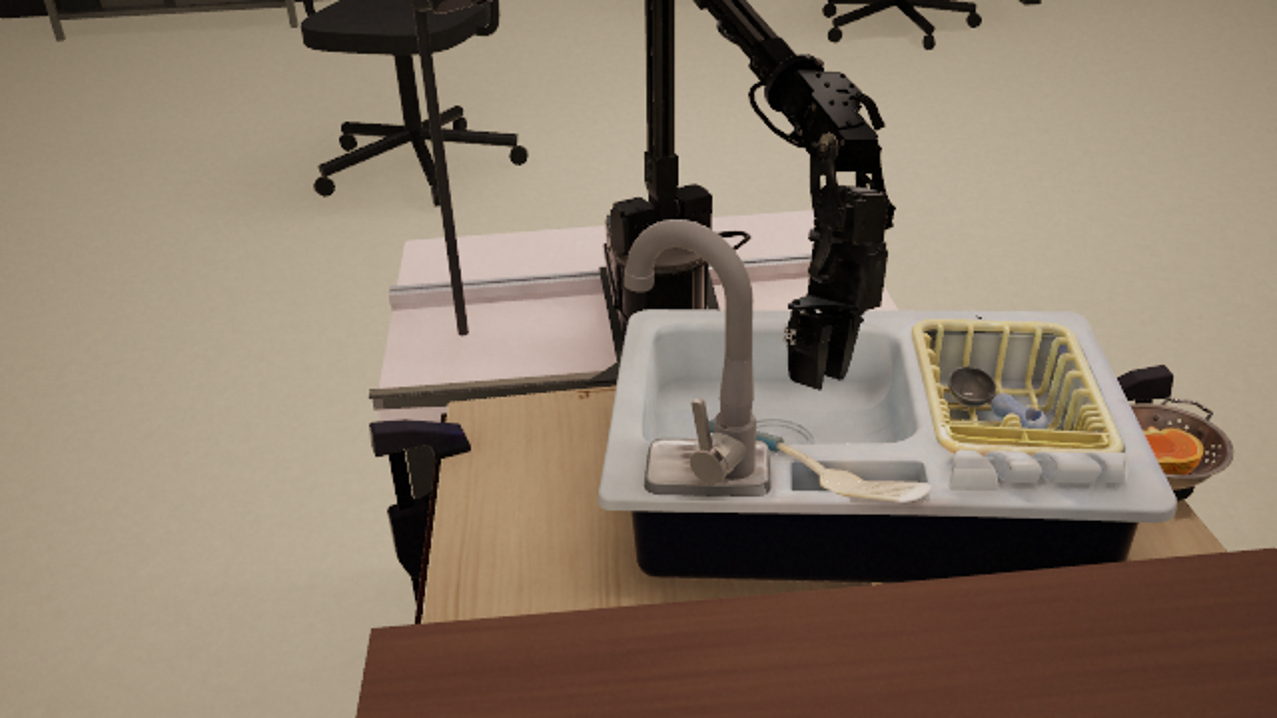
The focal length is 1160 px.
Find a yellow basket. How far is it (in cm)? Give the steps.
Location: (1006, 433)
Edge pixels: (924, 387), (1099, 387)
Apparent span = 1099 - 924 = 175 px
True span ~ 13.3 cm
Depth = focal length * true span / apparent span = 1160 * 13.3 / 175 = 88.2 cm
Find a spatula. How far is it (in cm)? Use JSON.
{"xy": [827, 477], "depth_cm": 80.6}
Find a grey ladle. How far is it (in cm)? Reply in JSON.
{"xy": [968, 389], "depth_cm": 96.5}
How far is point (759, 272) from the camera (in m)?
1.327
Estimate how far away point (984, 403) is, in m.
0.941
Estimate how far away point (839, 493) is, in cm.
78.9
